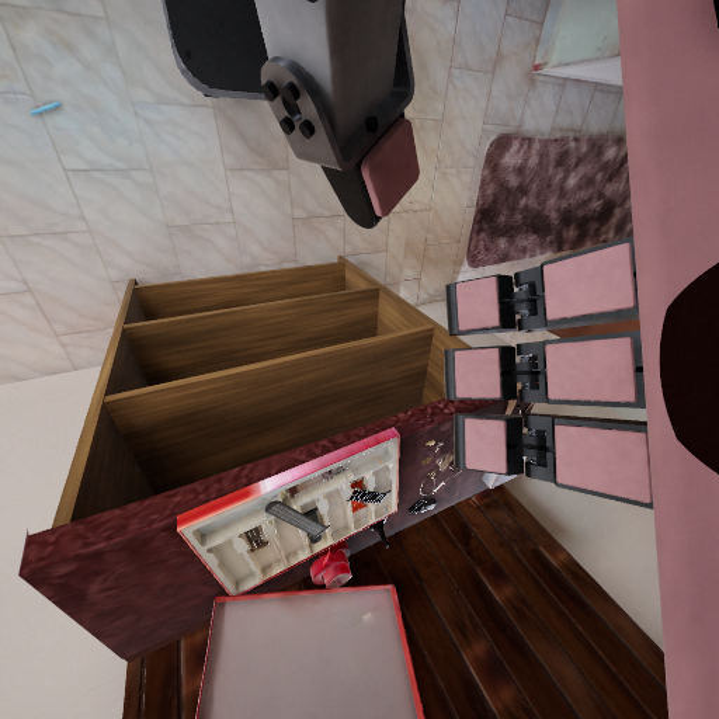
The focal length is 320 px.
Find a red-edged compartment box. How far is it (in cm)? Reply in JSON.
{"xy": [208, 525], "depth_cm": 44.8}
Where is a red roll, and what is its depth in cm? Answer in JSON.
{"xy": [339, 573], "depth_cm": 58.0}
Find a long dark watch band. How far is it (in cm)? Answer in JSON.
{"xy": [298, 520], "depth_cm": 50.1}
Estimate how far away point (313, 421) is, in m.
0.905
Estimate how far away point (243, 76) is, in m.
0.715
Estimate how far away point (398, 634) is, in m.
0.583
